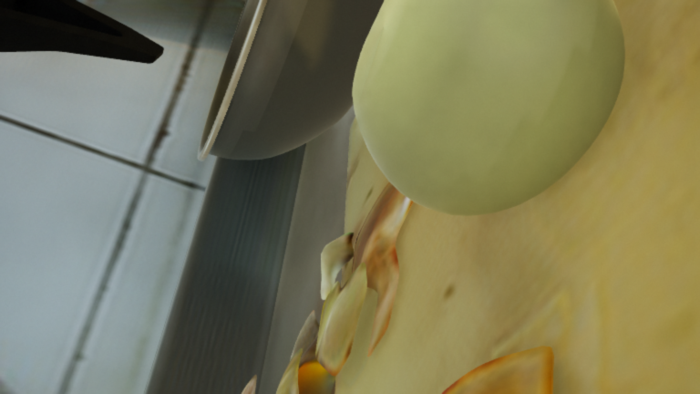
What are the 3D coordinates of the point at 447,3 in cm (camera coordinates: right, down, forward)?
(1.8, -3.6, 14.6)

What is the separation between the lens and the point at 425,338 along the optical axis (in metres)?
0.22

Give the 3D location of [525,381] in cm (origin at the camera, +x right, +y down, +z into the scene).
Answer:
(3.4, 3.6, 15.2)

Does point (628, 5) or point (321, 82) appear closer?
point (628, 5)

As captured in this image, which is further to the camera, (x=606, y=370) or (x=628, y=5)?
(x=628, y=5)

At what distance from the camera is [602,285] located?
0.14 meters

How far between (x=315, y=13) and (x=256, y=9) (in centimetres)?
3.2

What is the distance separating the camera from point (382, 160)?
0.538 feet

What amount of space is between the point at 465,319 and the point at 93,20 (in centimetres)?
18.3

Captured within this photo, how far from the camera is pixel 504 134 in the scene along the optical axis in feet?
0.47

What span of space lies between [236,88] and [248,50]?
0.089 feet

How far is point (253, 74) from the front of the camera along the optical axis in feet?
1.35

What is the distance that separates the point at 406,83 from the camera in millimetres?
150

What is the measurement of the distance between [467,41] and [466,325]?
0.264 ft

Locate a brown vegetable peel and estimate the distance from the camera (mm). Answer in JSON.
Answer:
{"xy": [384, 234], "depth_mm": 272}

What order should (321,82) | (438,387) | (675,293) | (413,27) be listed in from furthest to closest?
(321,82)
(438,387)
(413,27)
(675,293)

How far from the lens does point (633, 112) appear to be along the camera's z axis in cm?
15.5

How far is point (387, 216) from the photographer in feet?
0.91
